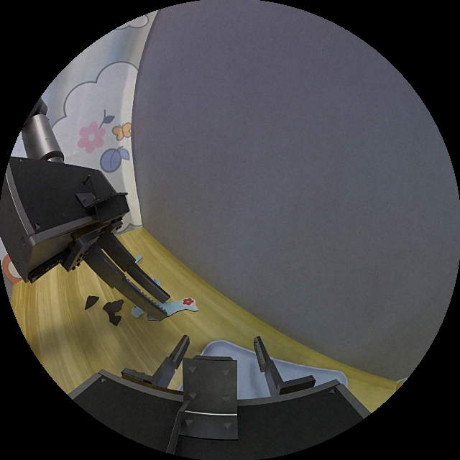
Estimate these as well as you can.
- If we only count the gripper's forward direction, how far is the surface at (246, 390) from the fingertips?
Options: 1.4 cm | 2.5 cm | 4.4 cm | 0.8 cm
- 2.5 cm
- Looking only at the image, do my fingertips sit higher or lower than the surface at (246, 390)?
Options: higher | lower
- higher
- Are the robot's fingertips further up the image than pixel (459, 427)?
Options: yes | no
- yes
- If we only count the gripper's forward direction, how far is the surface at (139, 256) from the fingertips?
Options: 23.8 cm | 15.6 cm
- 23.8 cm
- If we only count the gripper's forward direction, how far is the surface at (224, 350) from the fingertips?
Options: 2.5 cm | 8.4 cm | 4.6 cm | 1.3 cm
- 8.4 cm
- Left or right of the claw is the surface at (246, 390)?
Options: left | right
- right
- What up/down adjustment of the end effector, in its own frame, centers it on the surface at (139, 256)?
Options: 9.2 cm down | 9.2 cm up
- 9.2 cm up
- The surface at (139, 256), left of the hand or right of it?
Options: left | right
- left
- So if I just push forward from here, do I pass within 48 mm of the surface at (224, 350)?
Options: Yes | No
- No
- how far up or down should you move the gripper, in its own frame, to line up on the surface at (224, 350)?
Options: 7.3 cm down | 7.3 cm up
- 7.3 cm down
